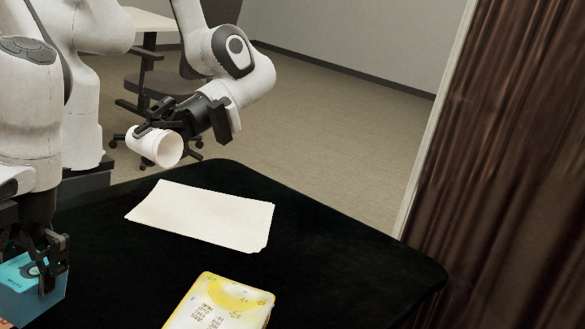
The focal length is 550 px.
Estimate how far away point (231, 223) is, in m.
1.235
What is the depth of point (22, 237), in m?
0.729
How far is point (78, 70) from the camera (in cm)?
126.9
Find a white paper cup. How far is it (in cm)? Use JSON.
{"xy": [146, 150], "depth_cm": 105.1}
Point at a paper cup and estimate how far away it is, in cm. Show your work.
Location: (162, 153)
Edges: (168, 132), (168, 168)
Span in pixels = 168 − 132 = 36 px
Real span ≈ 7.4 cm
Distance = focal length × real span ÷ span in pixels = 550 × 7.4 ÷ 36 = 113.1 cm
